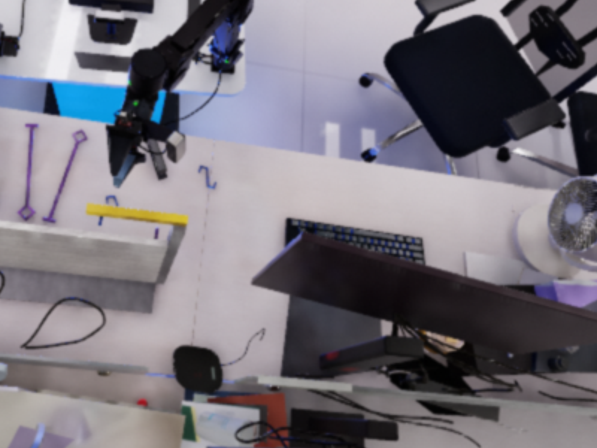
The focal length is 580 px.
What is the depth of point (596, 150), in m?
2.120
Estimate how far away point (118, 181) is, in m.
0.993
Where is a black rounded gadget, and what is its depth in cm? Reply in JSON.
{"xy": [203, 372], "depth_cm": 125.9}
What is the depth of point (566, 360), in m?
1.271
